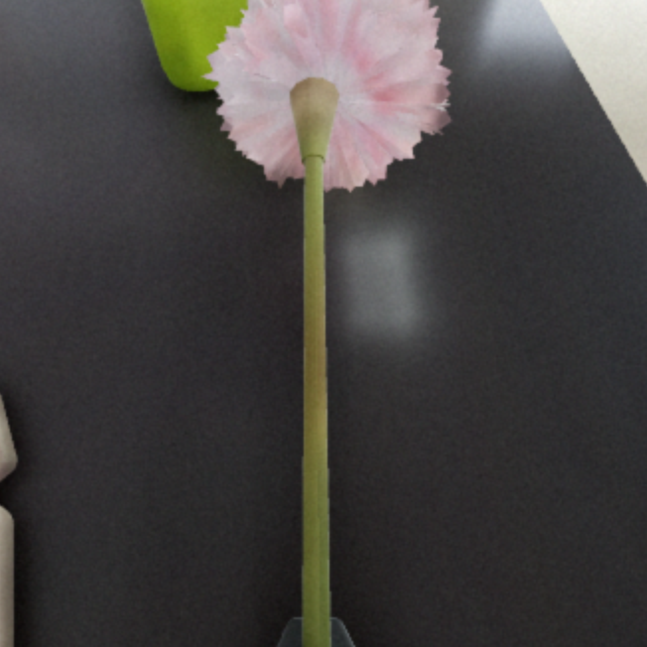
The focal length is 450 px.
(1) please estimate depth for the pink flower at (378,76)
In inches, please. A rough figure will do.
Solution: It's about 5 in away.
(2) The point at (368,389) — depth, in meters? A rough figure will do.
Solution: 0.15 m from the camera.
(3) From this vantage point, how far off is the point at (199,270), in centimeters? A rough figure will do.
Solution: 17 cm from the camera.
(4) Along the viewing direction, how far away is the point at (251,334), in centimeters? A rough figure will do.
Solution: It's about 15 cm away.
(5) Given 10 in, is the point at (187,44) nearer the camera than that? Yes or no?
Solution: Yes
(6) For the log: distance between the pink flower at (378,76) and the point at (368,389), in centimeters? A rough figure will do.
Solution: Around 9 cm, point to point.
